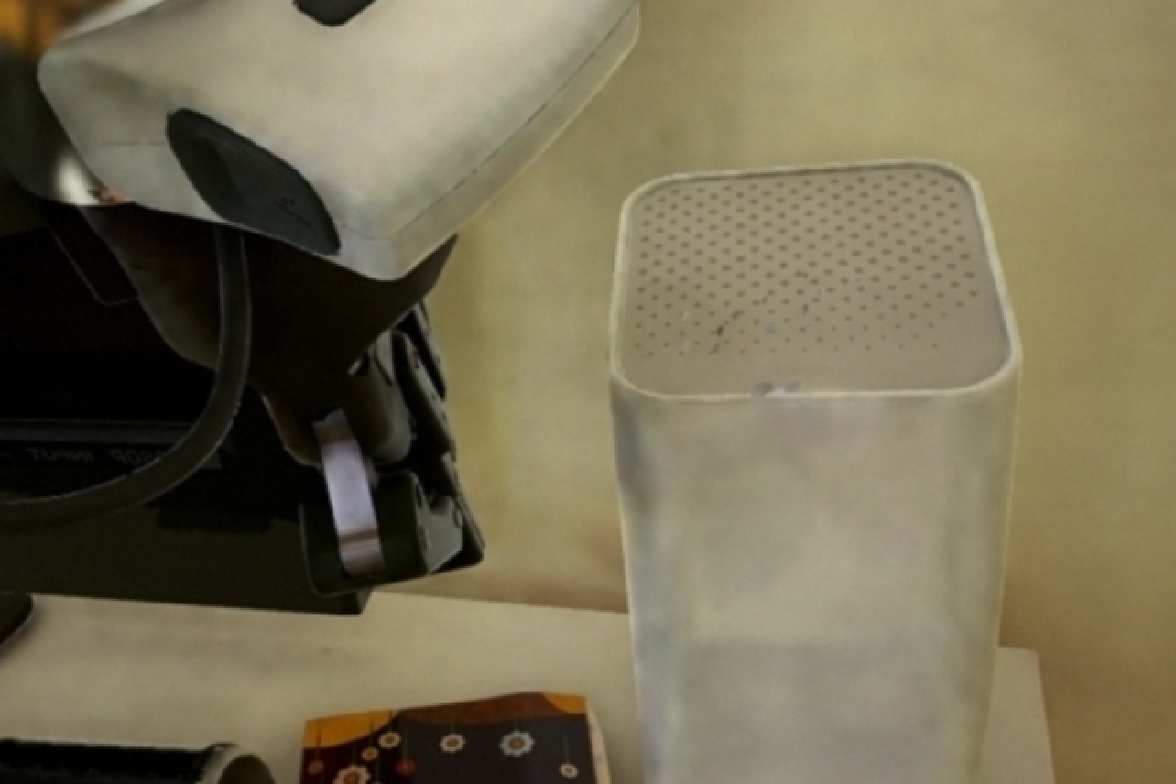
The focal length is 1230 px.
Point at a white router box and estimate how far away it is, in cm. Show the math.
Pixel: (808, 436)
Edge pixels: (620, 529), (1008, 529)
Apparent size = 1008 - 620 = 388 px
Physical size ≈ 9.9 cm
Depth = focal length * physical size / apparent size = 1230 * 9.9 / 388 = 31.4 cm
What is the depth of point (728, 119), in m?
0.459
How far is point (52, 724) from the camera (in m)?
0.521
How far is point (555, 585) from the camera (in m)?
0.590
